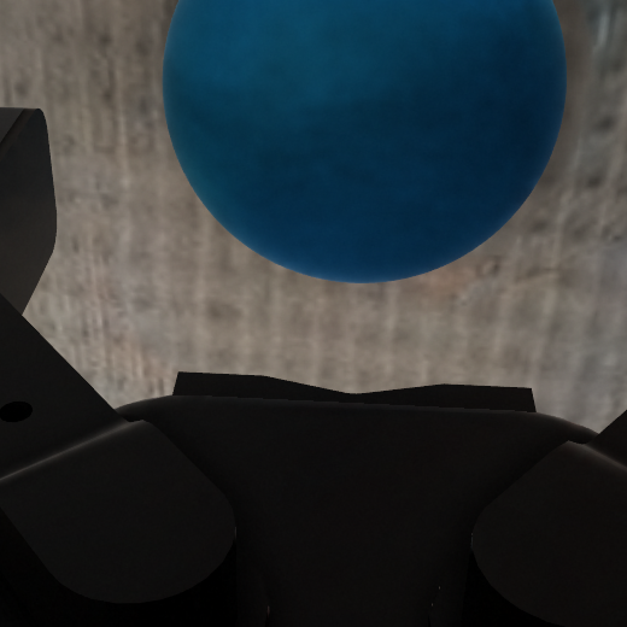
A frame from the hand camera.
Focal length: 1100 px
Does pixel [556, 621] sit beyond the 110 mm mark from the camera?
No.
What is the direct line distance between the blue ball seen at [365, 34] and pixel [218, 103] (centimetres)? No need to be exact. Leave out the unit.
2
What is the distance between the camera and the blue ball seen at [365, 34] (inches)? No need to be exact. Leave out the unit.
6
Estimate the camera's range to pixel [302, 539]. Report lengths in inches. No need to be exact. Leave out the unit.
3
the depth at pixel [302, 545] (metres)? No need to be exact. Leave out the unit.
0.08
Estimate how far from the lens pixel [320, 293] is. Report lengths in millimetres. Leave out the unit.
234
